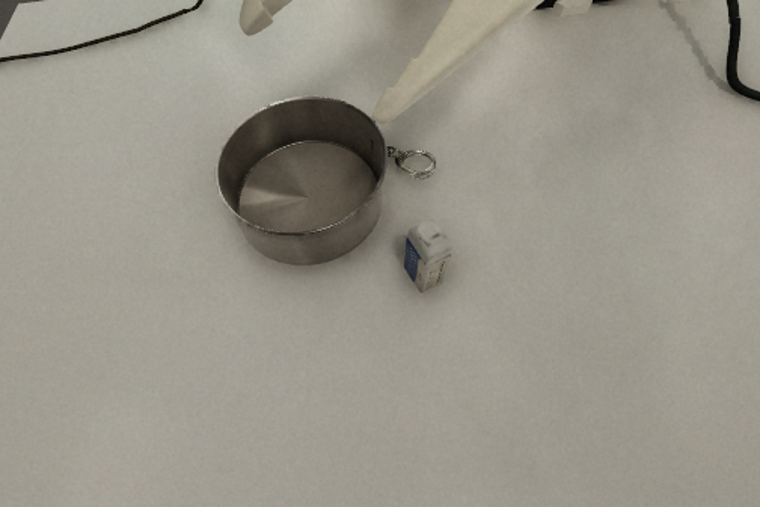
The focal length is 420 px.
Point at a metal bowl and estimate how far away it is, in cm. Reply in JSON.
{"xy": [276, 159], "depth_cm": 23.0}
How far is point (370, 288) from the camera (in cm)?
19.4
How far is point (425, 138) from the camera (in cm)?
22.8
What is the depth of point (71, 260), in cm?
22.2
